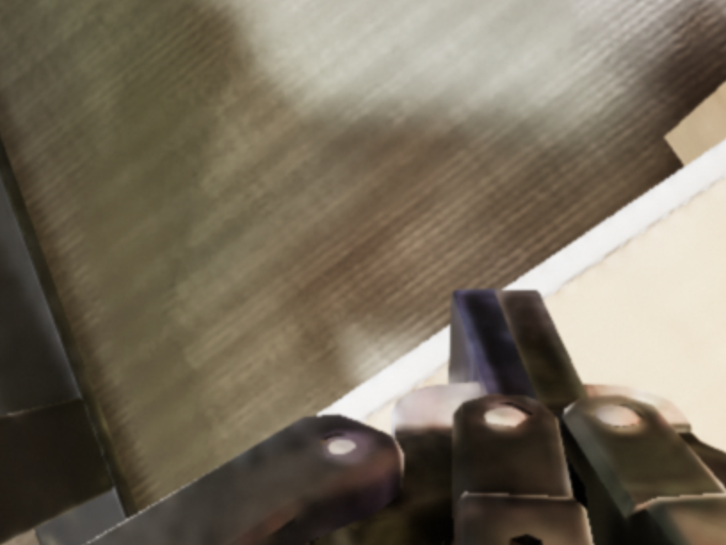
From where the picture was taken, the spot at <301, 519> is about 10.9 cm away.
The real-world distance between the spot at <376, 250> and the spot at <321, 419> is approximately 84.2 cm.
The depth of the spot at <376, 250> is 96.5 cm.
Between the spot at <20, 335> and the spot at <321, 419>, the nearer to the camera turns out to be the spot at <321, 419>.
The estimated depth of the spot at <82, 143> from the camera is 99.8 cm.
The estimated depth of the spot at <285, 472> from the camera is 11.3 cm.
The camera sees the spot at <209, 73> at a depth of 98.6 cm.
The straight-line distance between the spot at <301, 519> and the spot at <82, 143> is 93.3 cm.
